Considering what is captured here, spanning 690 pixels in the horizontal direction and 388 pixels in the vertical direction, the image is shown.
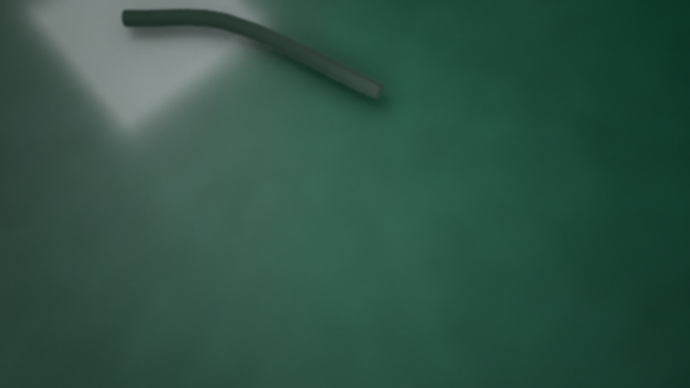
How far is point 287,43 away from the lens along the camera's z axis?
0.156 metres

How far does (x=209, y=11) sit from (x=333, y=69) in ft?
0.128

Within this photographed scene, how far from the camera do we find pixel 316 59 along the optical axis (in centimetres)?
15.4

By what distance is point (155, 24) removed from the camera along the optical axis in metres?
0.163

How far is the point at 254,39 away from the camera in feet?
0.526

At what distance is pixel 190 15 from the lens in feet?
0.529

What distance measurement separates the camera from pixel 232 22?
0.523 ft

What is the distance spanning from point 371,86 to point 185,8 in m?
0.057

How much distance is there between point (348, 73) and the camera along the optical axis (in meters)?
0.152

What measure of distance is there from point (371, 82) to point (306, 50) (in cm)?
2.0

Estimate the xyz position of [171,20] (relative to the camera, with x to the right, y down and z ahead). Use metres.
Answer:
(-0.047, -0.047, 0.162)

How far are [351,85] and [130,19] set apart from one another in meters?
0.064

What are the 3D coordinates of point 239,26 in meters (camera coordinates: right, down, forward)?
(-0.028, -0.045, 0.159)

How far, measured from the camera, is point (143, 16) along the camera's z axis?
0.162 metres

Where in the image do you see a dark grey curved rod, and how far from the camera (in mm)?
[325, 63], 153 mm
